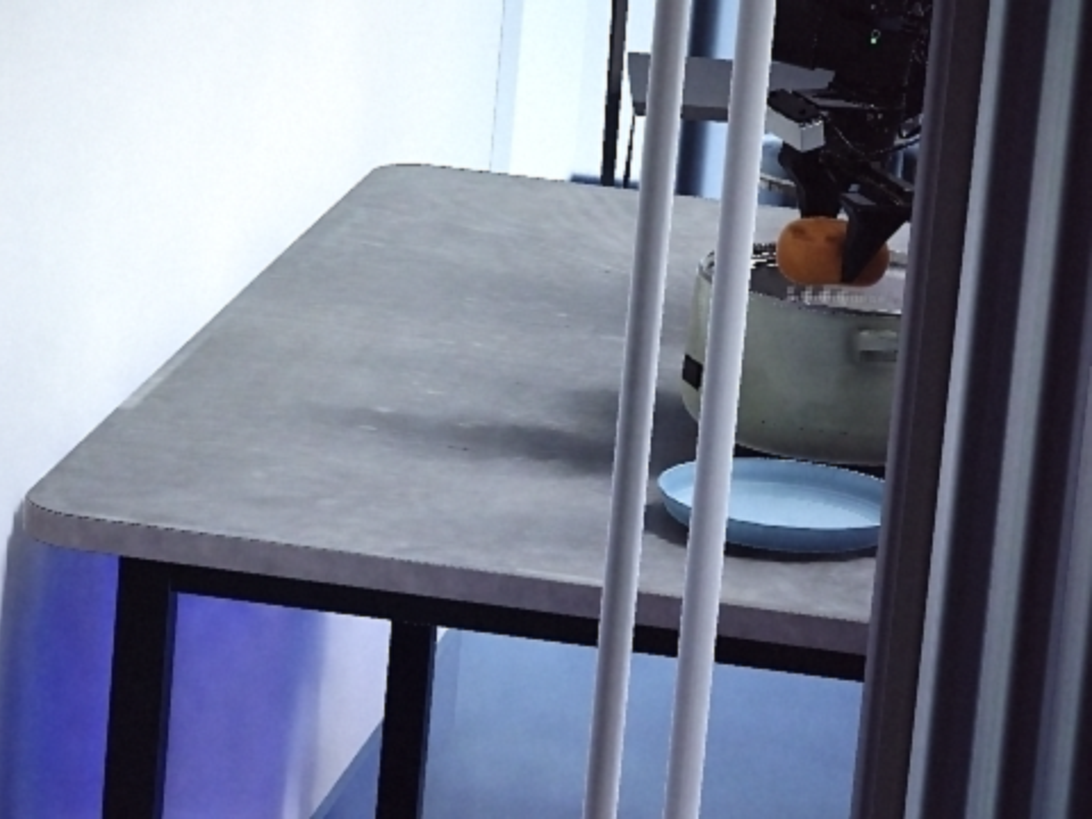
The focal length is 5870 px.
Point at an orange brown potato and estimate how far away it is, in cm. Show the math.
Position in the image: (808, 255)
Endpoints: (831, 284), (834, 218)
Apparent size = √((834 − 831)² + (284 − 218)²) = 66 px
Real size ≈ 5.2 cm
Distance from the camera = focal length × real size / apparent size = 5870 × 5.2 / 66 = 462.5 cm
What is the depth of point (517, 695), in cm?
657.7
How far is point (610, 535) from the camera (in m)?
3.575
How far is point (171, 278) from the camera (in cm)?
481.9
